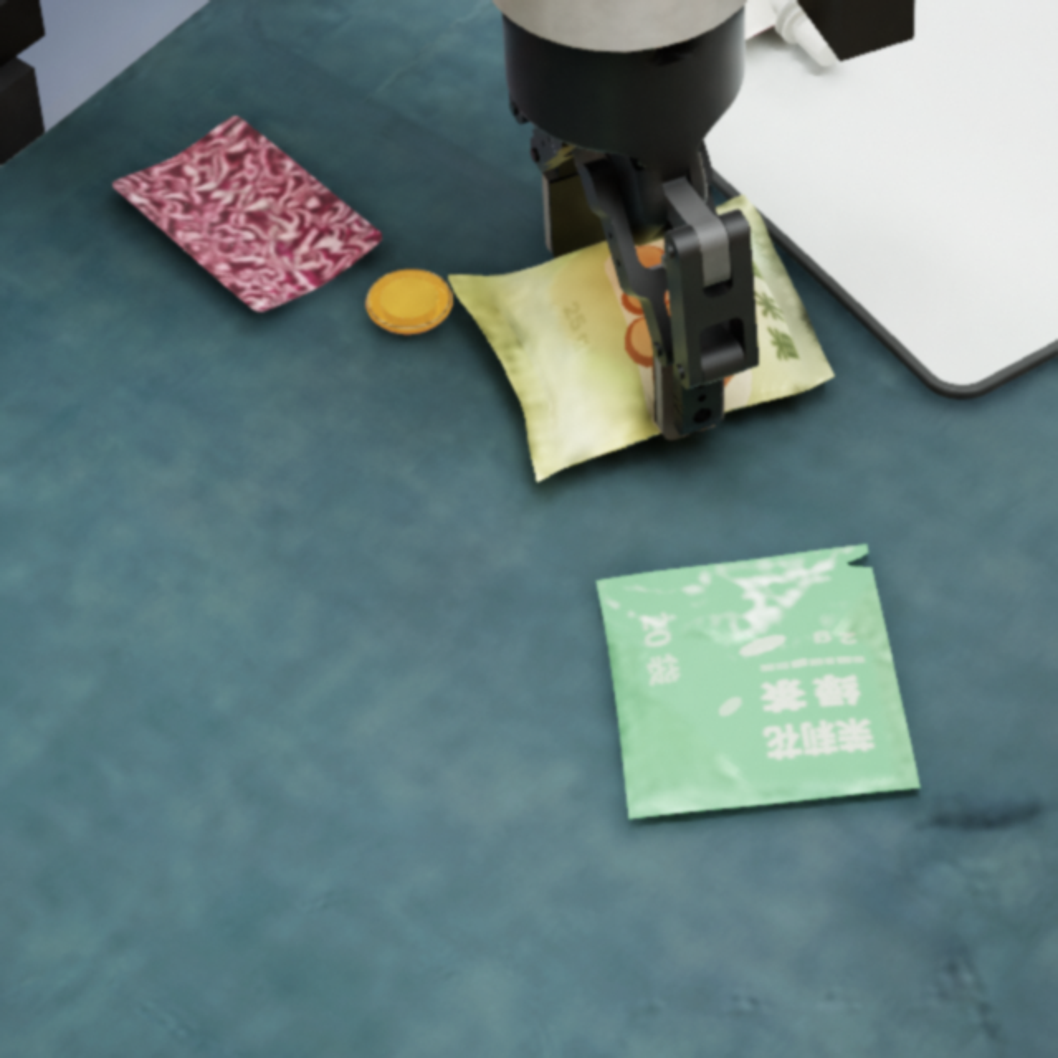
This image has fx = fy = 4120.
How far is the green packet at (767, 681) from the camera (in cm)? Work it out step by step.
Actual span ≈ 8.7 cm
Edges: (617, 701), (894, 665)
Span in pixels = √((894 − 617)² + (701 − 665)²) = 279 px
Distance = focal length × actual span ÷ span in pixels = 4120 × 8.7 ÷ 279 = 128.5 cm
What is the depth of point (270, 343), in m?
1.40
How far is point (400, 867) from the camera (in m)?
1.24
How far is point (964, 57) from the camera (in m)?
1.47
